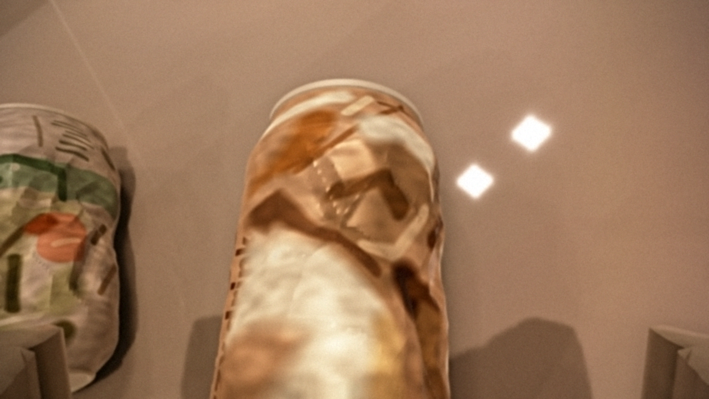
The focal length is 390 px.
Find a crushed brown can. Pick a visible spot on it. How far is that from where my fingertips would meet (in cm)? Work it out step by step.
Where the fingertips would meet: pixel (356, 341), depth ≈ 8.1 cm
Crushed brown can: pixel (327, 254), depth ≈ 9.5 cm
Forward = object depth - fingertip depth = 9.5 - 8.1 = 1.4 cm
Right of the fingertips ≈ -0.7 cm
Down from the fingertips ≈ -1.6 cm
Total distance = √(forward² + right² + down²) = √(1.4² + (-0.7)² + (-1.6)²) = 2.2 cm
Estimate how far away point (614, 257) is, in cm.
12.9
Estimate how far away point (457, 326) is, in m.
0.13
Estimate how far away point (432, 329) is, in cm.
10.2
